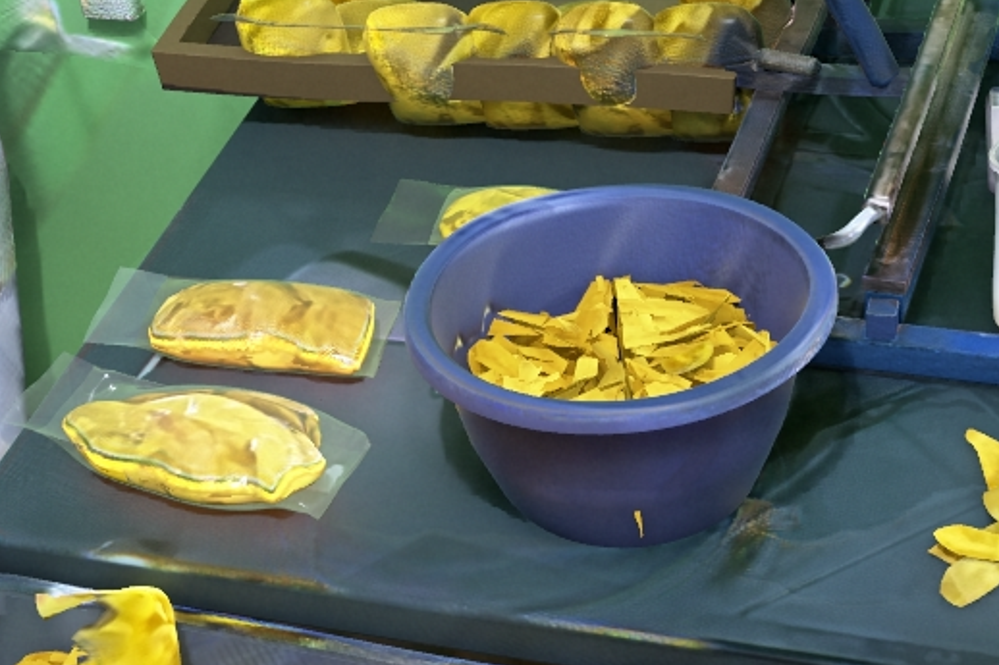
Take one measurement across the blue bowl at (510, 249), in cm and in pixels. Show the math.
Physical size ≈ 25.2 cm
Edges: (430, 254), (779, 430)
Apparent size = sqrt((779 - 430)^2 + (430 - 254)^2) = 391 px
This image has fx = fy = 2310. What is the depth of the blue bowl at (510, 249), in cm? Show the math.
Distance = focal length * physical size / apparent size = 2310 * 25.2 / 391 = 148.9 cm
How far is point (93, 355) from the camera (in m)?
1.652
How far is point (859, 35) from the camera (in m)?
1.681
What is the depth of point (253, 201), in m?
1.808
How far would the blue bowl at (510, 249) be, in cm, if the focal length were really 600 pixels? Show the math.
Distance = focal length * physical size / apparent size = 600 * 25.2 / 391 = 38.7 cm
